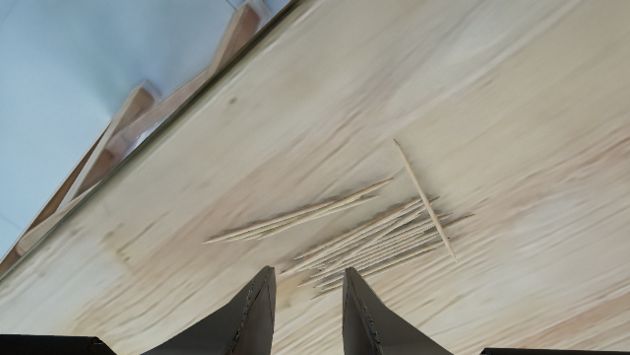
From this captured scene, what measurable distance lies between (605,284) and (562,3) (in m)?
0.133

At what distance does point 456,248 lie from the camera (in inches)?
8.68

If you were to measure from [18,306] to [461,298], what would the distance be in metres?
0.220

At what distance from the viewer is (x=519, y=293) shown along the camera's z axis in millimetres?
234

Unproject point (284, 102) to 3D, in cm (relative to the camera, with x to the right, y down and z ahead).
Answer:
(-1.1, -2.7, 18.4)

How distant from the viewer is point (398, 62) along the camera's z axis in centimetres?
17.3

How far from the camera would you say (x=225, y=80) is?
0.181m

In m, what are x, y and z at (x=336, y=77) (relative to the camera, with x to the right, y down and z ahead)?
(0.007, -0.035, 0.178)

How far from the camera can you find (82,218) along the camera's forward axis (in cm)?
22.3

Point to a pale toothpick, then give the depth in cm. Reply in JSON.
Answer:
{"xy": [431, 210], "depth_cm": 20.3}

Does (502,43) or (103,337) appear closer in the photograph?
(502,43)

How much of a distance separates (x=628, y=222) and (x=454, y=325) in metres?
0.091

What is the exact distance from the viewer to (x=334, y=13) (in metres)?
0.165

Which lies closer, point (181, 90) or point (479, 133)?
point (479, 133)

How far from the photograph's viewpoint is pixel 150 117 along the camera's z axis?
2.729ft

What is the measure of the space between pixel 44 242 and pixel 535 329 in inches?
9.26

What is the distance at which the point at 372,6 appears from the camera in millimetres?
163

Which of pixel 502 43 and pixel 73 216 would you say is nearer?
pixel 502 43
